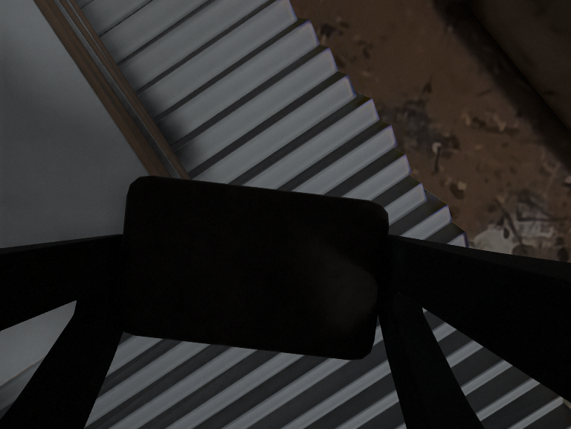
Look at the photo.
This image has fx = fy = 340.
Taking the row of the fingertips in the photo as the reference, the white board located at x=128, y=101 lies above it.
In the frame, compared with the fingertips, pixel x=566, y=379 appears lower.
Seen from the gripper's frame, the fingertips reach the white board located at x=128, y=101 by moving 6.0cm to the left, 2.9cm up and 8.3cm forward.
